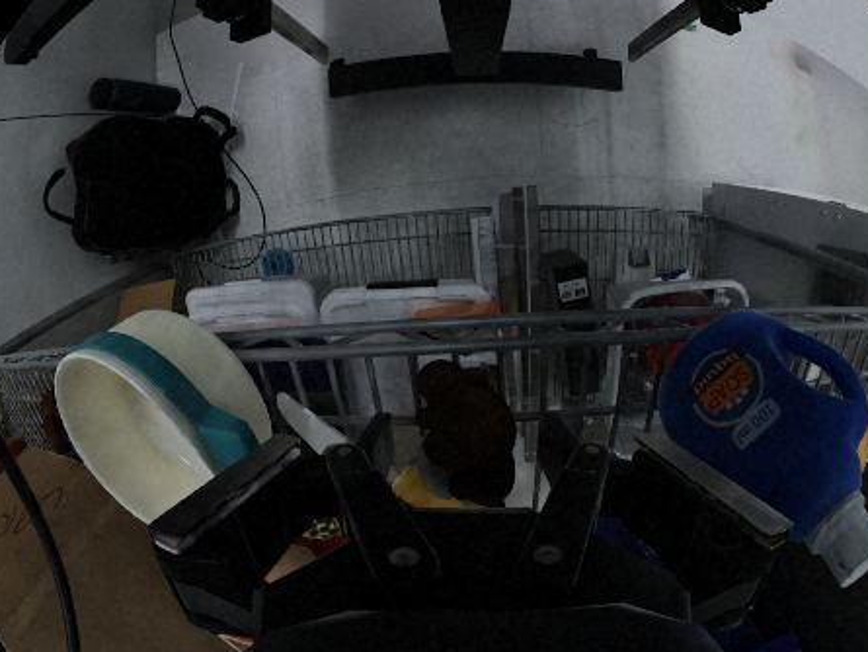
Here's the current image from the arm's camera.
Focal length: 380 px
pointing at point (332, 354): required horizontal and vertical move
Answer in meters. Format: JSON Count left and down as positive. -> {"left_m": 0.059, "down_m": -0.033}
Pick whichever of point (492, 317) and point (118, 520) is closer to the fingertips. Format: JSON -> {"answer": "point (492, 317)"}
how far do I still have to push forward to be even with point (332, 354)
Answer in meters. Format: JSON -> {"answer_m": 0.006}
